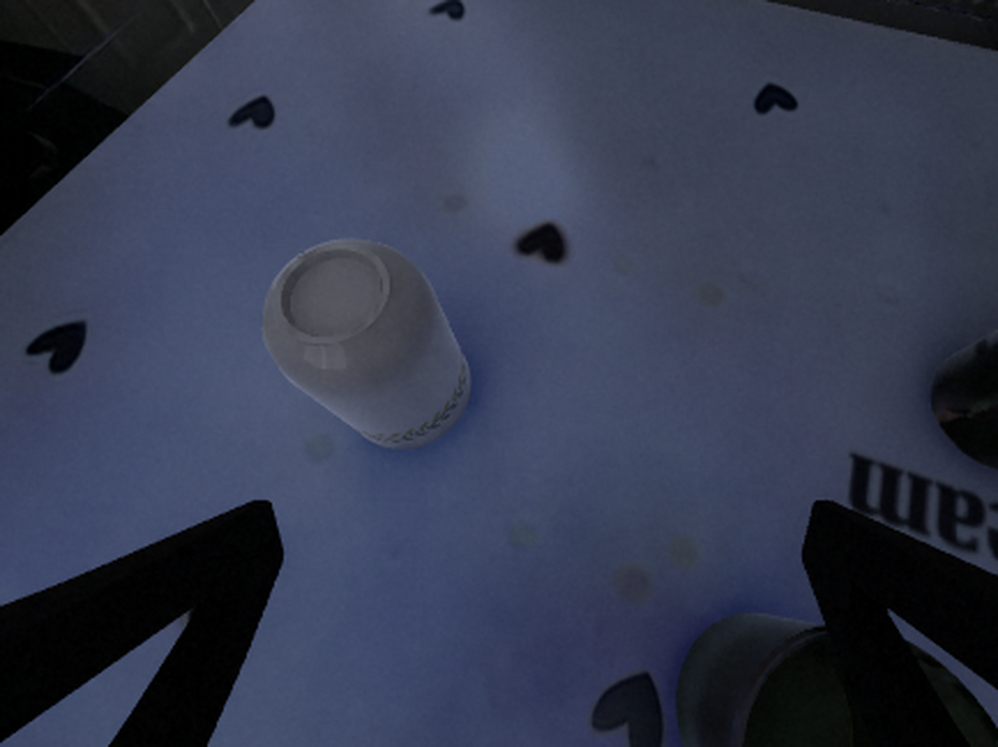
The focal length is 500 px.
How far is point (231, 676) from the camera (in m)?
0.081
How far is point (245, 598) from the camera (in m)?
0.084
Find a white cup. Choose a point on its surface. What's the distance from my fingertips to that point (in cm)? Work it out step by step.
Where the fingertips would meet: pixel (542, 529), depth ~ 9.4 cm
White cup: pixel (383, 365), depth ~ 16.7 cm
Forward = object depth - fingertip depth = 16.7 - 9.4 = 7.3 cm
Right of the fingertips ~ -5.4 cm
Down from the fingertips ~ -2.7 cm
Distance = sqrt(forward**2 + right**2 + down**2) = sqrt(7.3**2 + (-5.4)**2 + (-2.7)**2) = 9.5 cm
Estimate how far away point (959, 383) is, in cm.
23.2
